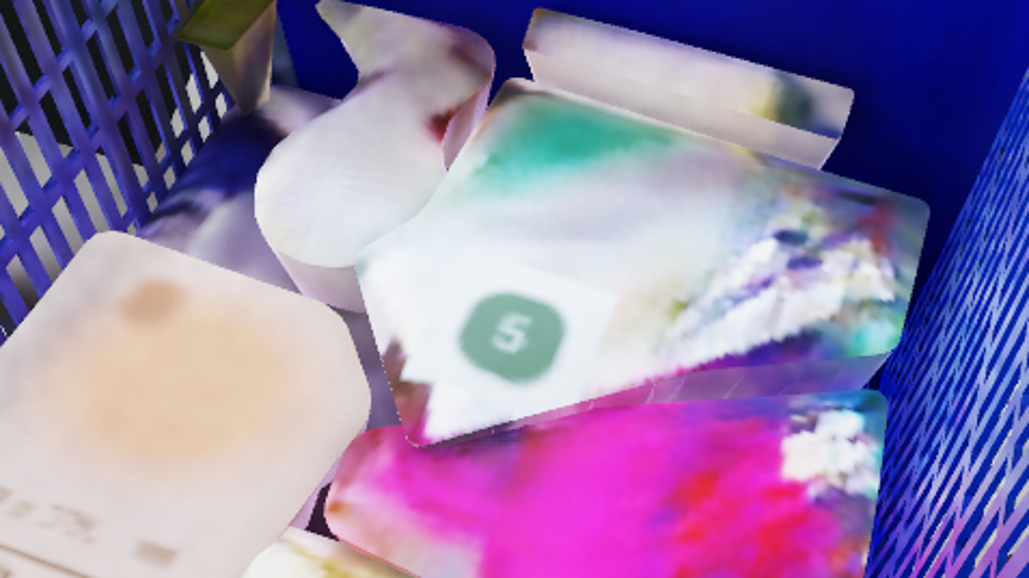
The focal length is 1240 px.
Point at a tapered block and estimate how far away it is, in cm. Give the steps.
Location: (229, 22)
Edge pixels: (213, 67), (276, 14)
Span in the image = √((276 − 213)² + (67 − 14)²) = 82 px
Real span ≈ 4.0 cm
Distance = focal length × real span / span in the image = 1240 × 4.0 / 82 = 60.5 cm
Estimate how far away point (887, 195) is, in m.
0.532
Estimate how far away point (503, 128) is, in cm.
53.6
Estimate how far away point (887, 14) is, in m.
0.535
